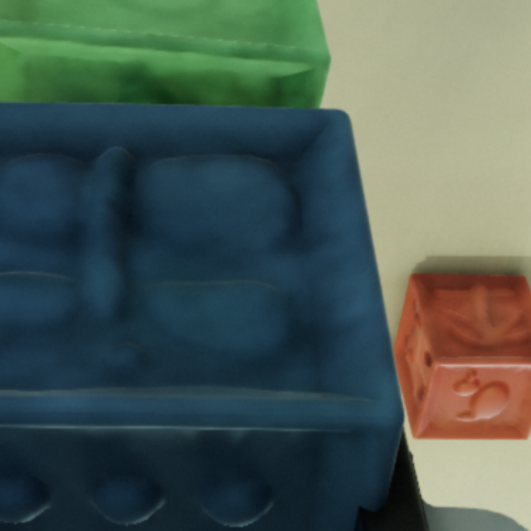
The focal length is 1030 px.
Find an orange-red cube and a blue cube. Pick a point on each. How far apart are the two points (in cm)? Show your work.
Orange-red cube: pixel (455, 344), depth ~ 45.3 cm
Blue cube: pixel (113, 316), depth ~ 11.1 cm
Offset in the image plane ~ 14.0 cm
Depth offset = 45.3 - 11.1 = 34.2 cm
Straight-line distance = sqrt(offset in the image plane**2 + depth offset**2) = sqrt(14.0**2 + 34.2**2) = 37.0 cm
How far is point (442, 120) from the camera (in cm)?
42.5
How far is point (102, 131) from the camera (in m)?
0.14
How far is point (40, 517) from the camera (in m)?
0.12
